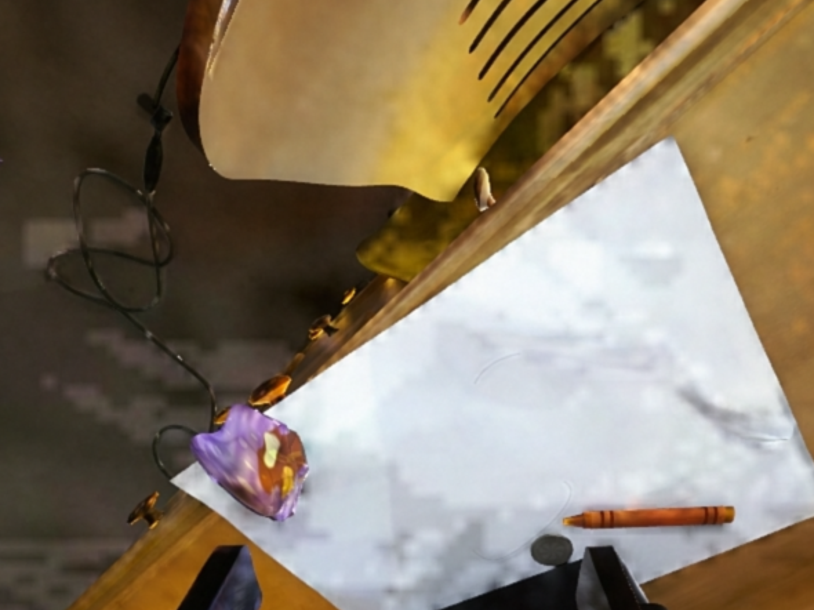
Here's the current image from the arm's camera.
Which is nearer the gripper: the white paper sheet at column 457, row 480, or the orange stick at column 678, row 519? Tell me briefly. -> The white paper sheet is nearest.
from the fingertips, is the spot at pixel column 377, row 232 under 700 millimeters away -> yes
Approach-axis distance from fingertips to the spot at pixel column 200, row 104, please. Tell me briefly. -> About 59 millimeters, forward only.
Give the horizontal offset in the image from the fingertips to the spot at pixel column 467, row 122. Tell me briefly. -> 23 millimeters to the right to line up with the spot at pixel column 467, row 122.
What distance along the pointing axis separates the jaws from the spot at pixel column 467, row 122? Tell me briefly. -> About 293 millimeters along the axis.
Work out how much the end effector should move sideways and vertically to point at the spot at pixel column 200, row 104. Tell me briefly. -> Go 66 millimeters to the left and 113 millimeters up.
